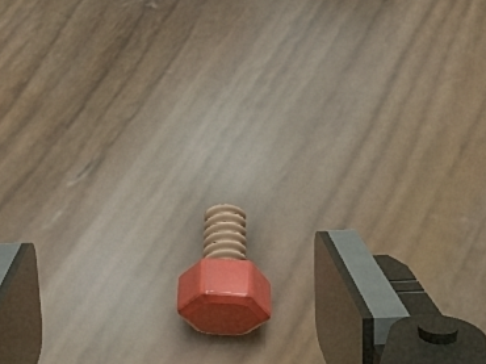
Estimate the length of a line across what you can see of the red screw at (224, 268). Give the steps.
Physical span: about 3.6 cm
Edge pixels: (224, 204), (224, 335)
Span in pixels = 335 - 204 = 131 px
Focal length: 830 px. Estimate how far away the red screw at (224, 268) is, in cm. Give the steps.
Depth = focal length * physical span / span in pixels = 830 * 3.6 / 131 = 22.8 cm
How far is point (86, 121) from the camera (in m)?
0.265
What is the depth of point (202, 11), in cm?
28.3
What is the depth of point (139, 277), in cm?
24.1
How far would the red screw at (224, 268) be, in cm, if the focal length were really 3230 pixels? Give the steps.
Depth = focal length * physical span / span in pixels = 3230 * 3.6 / 131 = 88.8 cm
